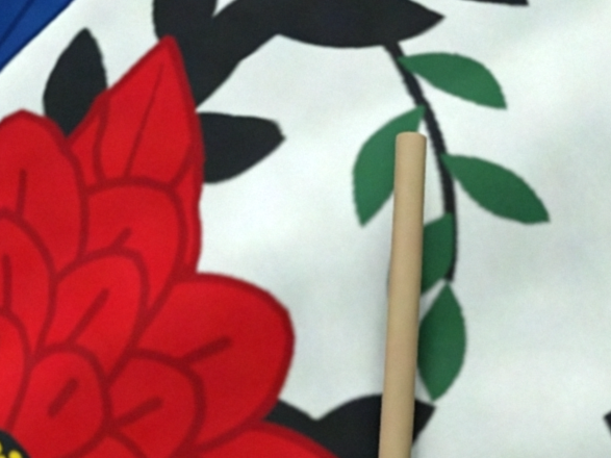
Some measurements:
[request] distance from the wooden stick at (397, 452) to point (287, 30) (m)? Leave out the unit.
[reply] 0.114
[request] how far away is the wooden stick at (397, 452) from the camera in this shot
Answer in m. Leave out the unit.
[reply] 0.157
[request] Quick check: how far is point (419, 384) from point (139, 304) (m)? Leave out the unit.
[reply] 0.073
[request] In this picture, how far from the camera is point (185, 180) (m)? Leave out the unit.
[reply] 0.181
